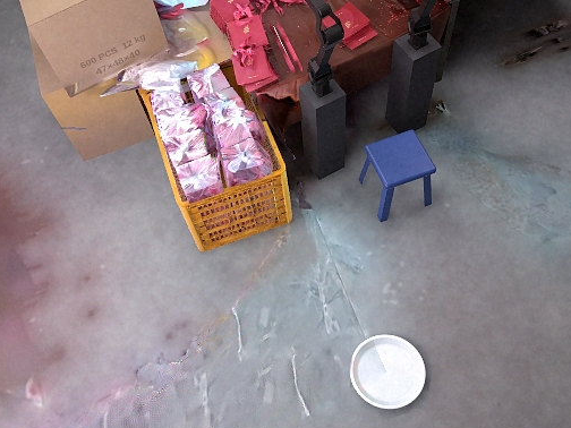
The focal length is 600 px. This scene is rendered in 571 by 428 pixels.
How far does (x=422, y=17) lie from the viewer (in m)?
2.36

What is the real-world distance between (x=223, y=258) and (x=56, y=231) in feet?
2.72

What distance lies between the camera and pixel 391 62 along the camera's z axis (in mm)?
2638

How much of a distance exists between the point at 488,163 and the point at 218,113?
4.230ft

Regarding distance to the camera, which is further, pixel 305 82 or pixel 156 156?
pixel 156 156

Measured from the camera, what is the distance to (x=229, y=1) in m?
2.58

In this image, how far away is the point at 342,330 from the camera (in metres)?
2.46

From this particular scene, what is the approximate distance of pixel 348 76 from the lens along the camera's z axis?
2566 millimetres

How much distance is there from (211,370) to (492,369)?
1.11 meters

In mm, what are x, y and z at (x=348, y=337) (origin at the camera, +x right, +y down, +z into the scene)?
(257, 509, 2441)

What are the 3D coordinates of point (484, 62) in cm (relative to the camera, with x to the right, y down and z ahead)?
(101.8, -77.5, 310.1)

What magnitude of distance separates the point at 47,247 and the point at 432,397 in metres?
1.83

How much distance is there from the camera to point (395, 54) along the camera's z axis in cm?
256.7

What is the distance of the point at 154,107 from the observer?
8.224 ft

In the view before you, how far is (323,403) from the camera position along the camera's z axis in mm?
2318

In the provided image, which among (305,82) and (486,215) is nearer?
(305,82)

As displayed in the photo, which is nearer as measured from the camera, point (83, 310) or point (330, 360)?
point (330, 360)
